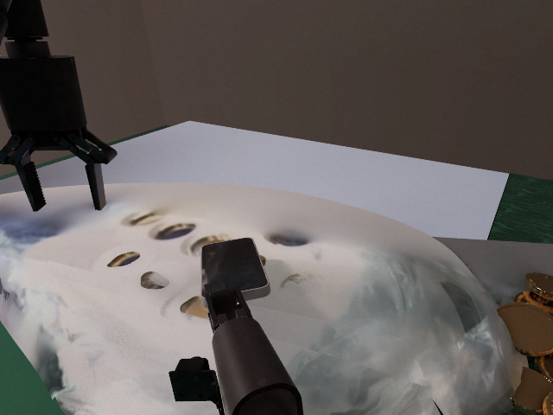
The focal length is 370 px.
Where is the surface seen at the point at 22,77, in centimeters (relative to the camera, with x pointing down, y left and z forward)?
(-14.5, 28.3, 41.1)

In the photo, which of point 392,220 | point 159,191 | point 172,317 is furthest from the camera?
point 159,191

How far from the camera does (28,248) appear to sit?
0.663 meters

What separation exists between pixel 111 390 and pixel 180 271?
17.5 cm

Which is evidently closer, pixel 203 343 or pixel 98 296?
pixel 203 343

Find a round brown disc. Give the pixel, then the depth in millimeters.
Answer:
[546, 282], 577 millimeters

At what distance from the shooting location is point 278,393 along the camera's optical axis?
21.6 cm

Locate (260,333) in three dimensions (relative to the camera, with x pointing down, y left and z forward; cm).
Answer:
(9.1, 1.2, 26.8)

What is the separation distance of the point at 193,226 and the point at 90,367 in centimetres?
27.6

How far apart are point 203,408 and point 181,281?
0.192 m

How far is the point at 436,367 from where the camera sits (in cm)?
40.7

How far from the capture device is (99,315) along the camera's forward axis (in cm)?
51.2

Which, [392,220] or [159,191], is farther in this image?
[159,191]

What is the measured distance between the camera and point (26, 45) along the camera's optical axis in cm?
40.0

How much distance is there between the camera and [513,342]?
1.564ft

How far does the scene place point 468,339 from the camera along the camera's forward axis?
1.430 ft

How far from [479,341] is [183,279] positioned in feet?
1.293

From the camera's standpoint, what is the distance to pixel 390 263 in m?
0.553
